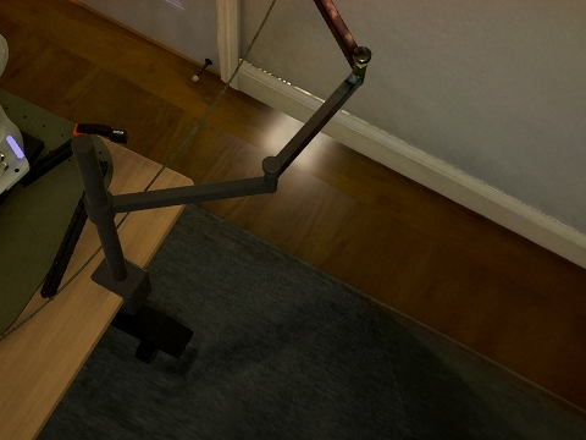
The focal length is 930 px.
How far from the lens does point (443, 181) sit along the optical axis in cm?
252.7

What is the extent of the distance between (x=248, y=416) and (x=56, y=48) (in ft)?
4.06

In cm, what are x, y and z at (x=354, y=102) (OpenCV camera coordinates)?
(16.5, -31.5, 247.1)

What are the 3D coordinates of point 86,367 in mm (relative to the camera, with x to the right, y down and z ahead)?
(-508, 362, 2304)

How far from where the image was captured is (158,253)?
96.58 inches

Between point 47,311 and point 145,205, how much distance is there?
0.32m

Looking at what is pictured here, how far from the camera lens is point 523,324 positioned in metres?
2.42

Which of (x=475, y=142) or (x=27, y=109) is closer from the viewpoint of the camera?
(x=27, y=109)

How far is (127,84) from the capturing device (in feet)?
8.86

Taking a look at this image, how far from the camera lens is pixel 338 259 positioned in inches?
97.53

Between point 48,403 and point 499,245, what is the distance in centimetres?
141.9

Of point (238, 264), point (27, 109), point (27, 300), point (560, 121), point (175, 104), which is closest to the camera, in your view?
point (27, 300)

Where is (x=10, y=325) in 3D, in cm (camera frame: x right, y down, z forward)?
(-46.6, 17.4, 155.0)

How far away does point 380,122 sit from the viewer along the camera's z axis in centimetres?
248.6

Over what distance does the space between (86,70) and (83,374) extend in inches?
36.16

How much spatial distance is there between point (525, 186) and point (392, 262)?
40.4 centimetres

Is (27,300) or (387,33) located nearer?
(27,300)

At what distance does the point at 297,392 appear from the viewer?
229.8 centimetres

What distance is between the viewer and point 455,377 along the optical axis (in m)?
2.34

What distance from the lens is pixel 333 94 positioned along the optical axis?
144.3 cm

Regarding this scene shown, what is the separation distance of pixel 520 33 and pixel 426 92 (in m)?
0.37

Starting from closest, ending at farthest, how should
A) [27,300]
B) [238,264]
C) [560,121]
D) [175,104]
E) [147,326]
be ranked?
1. [27,300]
2. [560,121]
3. [147,326]
4. [238,264]
5. [175,104]

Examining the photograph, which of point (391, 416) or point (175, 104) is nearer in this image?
point (391, 416)
